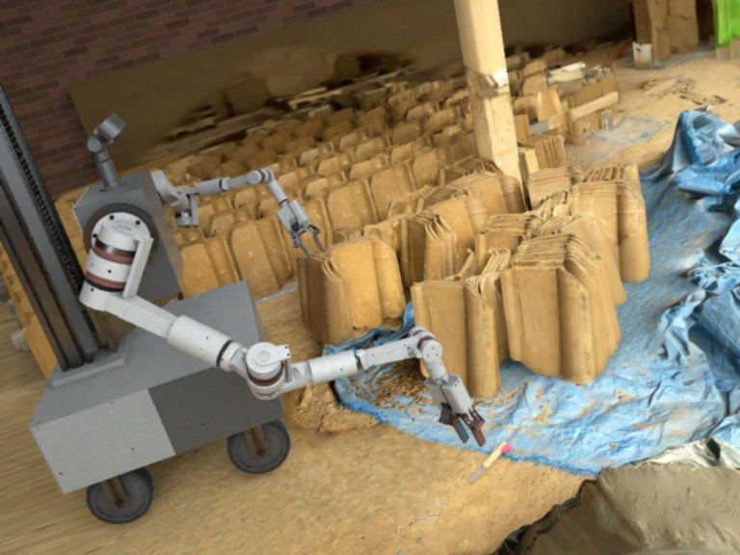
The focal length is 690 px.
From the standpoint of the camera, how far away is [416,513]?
1.59m

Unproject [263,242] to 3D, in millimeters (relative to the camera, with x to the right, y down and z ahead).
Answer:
(-471, -156, 3067)

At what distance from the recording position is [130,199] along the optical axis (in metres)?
1.63

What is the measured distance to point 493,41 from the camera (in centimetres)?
296.2

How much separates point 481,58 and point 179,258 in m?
1.70

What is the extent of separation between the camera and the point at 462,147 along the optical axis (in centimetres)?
345.4

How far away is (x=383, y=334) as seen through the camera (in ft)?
7.74

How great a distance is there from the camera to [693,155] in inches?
109.36

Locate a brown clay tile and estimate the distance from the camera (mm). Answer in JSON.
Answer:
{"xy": [320, 284], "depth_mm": 2468}

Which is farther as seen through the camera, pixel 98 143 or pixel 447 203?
pixel 447 203

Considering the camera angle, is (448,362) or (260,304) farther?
(260,304)

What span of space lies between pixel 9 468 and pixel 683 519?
2.02 meters

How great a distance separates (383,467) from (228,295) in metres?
0.70

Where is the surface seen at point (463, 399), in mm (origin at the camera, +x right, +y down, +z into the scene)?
(212, 275, 1563)

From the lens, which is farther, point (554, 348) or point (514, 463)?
point (554, 348)

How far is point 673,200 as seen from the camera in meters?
2.65

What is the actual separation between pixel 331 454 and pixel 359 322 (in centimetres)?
74.0

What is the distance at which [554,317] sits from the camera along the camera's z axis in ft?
6.27
